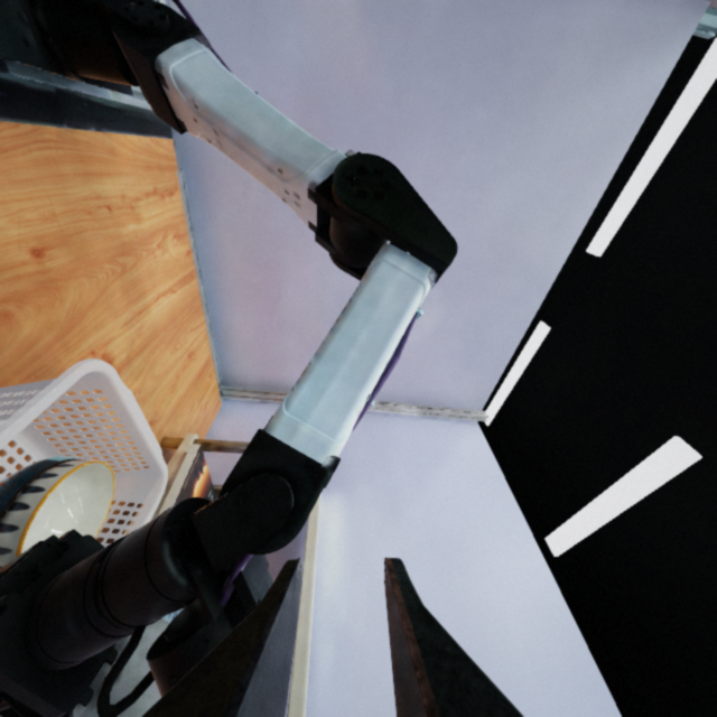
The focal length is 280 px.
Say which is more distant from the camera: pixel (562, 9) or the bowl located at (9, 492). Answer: pixel (562, 9)
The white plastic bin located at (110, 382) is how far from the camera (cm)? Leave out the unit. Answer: 29.4
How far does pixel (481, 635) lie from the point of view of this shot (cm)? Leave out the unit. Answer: 56.6
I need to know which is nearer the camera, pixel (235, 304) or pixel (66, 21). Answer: pixel (66, 21)
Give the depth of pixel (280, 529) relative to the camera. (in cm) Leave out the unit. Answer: 17.0
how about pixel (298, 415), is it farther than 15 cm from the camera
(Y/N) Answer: Y.
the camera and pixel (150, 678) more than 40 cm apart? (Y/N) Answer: N.
